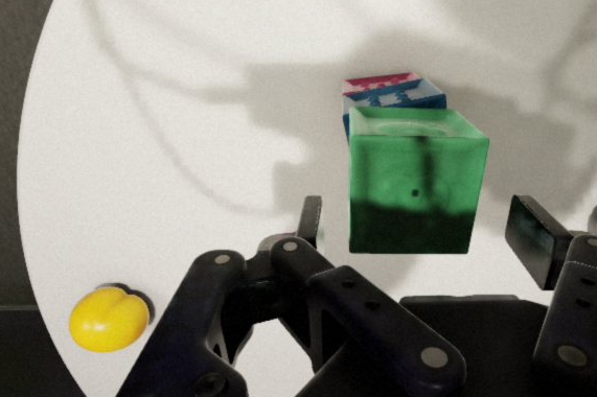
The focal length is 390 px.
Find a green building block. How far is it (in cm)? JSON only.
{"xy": [408, 184], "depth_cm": 16.1}
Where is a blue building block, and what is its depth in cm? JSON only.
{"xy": [430, 94], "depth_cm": 20.9}
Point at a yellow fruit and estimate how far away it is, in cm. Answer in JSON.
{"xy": [114, 309], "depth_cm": 34.3}
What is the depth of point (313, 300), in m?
0.096
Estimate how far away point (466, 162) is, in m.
0.158
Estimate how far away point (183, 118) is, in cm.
30.2
